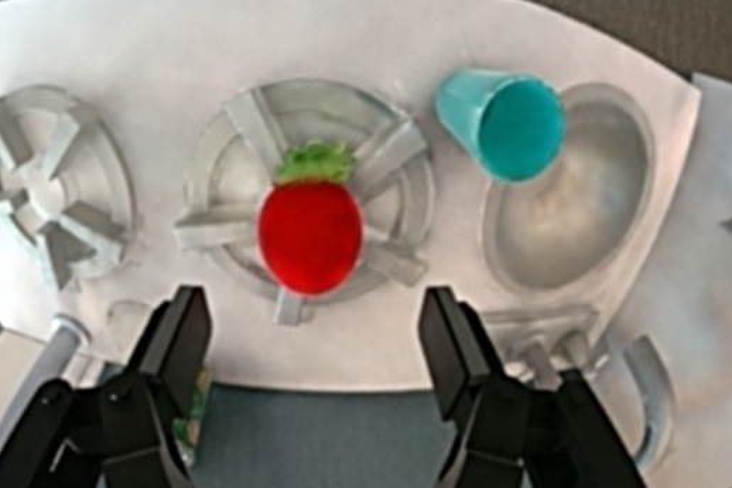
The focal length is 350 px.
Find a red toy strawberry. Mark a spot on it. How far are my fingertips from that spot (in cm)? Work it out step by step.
Where the fingertips would meet: at (314, 308), depth: about 10.8 cm
Red toy strawberry: at (318, 234), depth: about 13.3 cm
Ahead = object depth - fingertip depth = 13.3 - 10.8 = 2.5 cm
Right of the fingertips: about 0.1 cm
Down from the fingertips: about -2.1 cm
Total distance = sqrt(ahead^2 + right^2 + down^2) = sqrt(2.5^2 + 0.1^2 + (-2.1)^2) = 3.3 cm
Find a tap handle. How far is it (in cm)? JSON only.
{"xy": [575, 345], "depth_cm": 21.8}
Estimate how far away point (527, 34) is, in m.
0.142
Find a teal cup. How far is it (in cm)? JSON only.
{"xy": [516, 146], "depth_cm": 13.4}
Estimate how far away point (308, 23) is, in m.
0.144
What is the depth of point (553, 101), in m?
0.106
